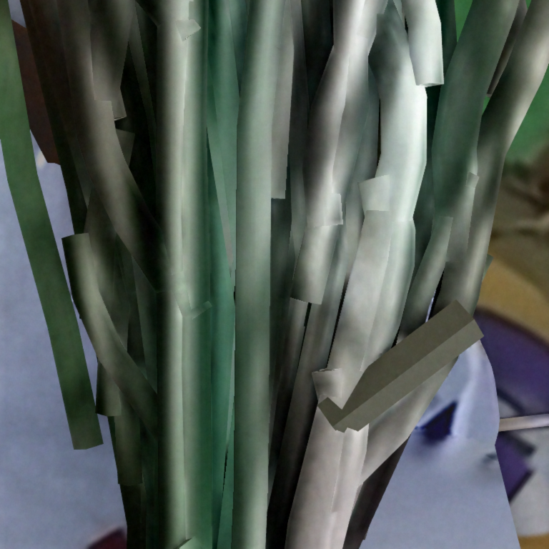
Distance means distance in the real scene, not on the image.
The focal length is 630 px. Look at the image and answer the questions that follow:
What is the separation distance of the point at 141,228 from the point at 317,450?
1.17 inches

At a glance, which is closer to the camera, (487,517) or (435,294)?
(435,294)

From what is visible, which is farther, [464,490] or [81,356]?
[464,490]

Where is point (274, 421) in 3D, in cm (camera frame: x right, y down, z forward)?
(0.0, 1.6, 7.1)

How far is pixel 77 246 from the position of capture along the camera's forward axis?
0.068m

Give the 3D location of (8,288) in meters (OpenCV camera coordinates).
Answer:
(-0.074, 0.004, 0.176)

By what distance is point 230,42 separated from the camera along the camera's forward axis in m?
0.070

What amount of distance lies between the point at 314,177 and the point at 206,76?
1.6cm

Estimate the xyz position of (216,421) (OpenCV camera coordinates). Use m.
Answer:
(-0.006, 0.016, 0.069)

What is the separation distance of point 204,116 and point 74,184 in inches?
0.70

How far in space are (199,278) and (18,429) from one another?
0.143m

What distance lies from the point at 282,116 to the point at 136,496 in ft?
0.151

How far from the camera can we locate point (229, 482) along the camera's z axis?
0.224ft

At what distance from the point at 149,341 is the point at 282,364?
0.015m

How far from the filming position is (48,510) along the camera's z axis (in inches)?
7.49

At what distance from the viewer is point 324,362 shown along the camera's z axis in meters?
0.069

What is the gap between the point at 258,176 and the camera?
64 mm

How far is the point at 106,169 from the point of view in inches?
2.60

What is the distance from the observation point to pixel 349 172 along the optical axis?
67mm

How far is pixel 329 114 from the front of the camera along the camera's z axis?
2.57 inches

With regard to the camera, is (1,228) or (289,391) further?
(1,228)
